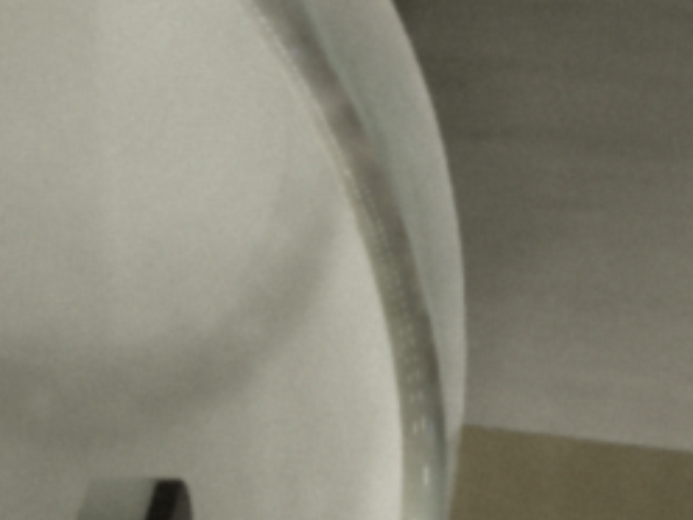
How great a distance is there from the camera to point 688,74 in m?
0.234

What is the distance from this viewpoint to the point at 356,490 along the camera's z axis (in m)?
0.213

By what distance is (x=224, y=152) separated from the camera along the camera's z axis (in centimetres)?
24.6

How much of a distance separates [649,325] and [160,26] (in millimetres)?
64

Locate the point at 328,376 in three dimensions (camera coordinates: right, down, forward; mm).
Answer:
(-2, 12, 232)

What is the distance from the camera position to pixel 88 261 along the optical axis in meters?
0.257

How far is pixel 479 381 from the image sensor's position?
25.6 cm

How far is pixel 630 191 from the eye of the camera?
0.242 meters

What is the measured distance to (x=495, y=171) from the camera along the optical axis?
0.245 m

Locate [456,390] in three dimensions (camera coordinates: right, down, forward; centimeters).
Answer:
(0.9, 1.1, 18.0)

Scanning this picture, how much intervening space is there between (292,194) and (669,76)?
4.4 cm

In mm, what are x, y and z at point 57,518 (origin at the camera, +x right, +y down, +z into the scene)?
(-33, 29, 253)

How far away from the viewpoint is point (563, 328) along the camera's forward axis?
9.87 inches

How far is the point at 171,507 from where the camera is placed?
0.496 feet
